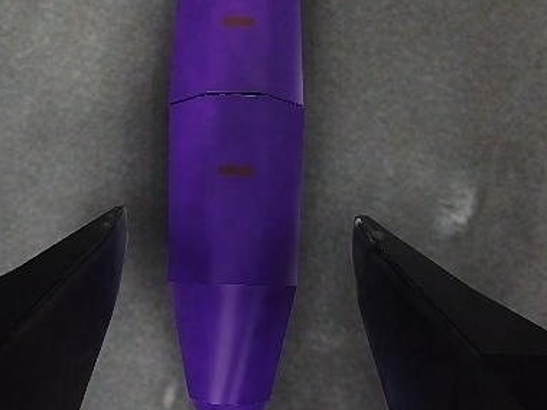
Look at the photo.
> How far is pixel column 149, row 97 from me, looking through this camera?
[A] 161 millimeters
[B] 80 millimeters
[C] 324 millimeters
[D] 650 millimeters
A
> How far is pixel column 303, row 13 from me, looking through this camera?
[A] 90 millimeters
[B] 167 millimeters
B
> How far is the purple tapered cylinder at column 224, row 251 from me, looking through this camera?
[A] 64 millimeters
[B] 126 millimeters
B
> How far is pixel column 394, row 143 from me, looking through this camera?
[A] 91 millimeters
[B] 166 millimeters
B
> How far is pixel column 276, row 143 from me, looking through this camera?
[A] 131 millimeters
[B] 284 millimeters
A
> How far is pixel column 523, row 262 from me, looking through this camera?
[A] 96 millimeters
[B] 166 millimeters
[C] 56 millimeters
B
